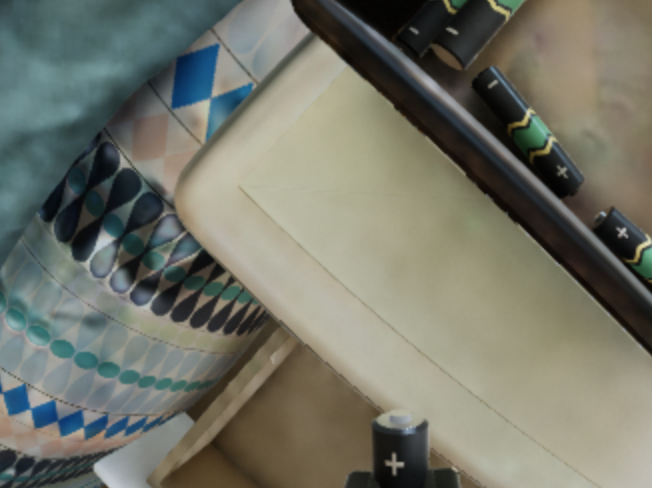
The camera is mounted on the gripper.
> camera to the small battery seen at column 519, row 115 distance pls
In inches, please. Roughly is fine. Just the number.
5
> what depth is the point at column 635, row 133 at
In inches, please. Roughly is fine. Just the number.
5
> Let me check the distance from the point at column 13, row 131 to the point at column 479, row 1. In inches, please. Roughly is fine. Just the number.
7
> Roughly how far is the point at column 221, row 433 from the point at column 635, row 133 in the actual scene (inches)? Roughly is fine. Just the number.
13
> Where along the depth axis is the point at column 479, row 1, counting from the camera (inches)? Roughly is fine. Just the number.
5
> So how far is the small battery seen at column 519, row 115 from the point at column 403, row 183 (inches)? Roughly is fine. Just the number.
2
> How far apart are the point at column 281, row 137 and the point at column 611, row 127 in real space, point to point (inches)? Roughly is fine. Just the number.
4
> Estimate the camera's range to the point at column 611, row 127. In inches, please. Roughly is fine. Just the number.
5
